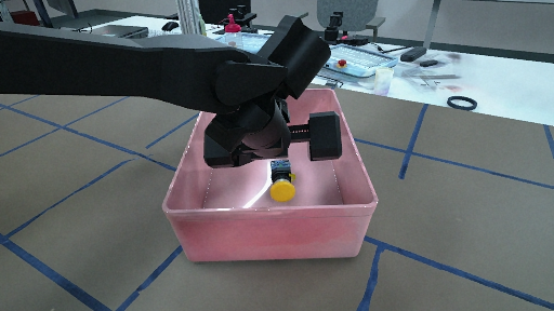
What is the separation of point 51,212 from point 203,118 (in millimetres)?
279

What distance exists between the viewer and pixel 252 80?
0.860 feet

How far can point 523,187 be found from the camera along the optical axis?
504 millimetres

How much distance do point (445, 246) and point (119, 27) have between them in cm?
181.4

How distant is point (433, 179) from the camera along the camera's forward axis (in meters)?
0.526

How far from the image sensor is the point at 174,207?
1.218 feet

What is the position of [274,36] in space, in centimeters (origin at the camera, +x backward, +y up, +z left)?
(-30.8, 11.9, 0.3)

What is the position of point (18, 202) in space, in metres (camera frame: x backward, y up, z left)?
(-0.508, -0.077, 0.422)

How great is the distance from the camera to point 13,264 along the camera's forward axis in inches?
16.15

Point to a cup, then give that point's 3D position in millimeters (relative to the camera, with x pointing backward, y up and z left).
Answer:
(384, 80), at (-960, 233, -333)

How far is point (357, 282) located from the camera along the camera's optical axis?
37.5 centimetres

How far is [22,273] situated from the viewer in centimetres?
39.8

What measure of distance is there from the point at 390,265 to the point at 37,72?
15.77 inches

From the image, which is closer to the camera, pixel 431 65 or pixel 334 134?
pixel 334 134

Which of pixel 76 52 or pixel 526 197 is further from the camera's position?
pixel 526 197

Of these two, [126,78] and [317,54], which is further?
[317,54]

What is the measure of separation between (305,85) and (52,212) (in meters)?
0.447

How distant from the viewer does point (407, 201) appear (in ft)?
1.593
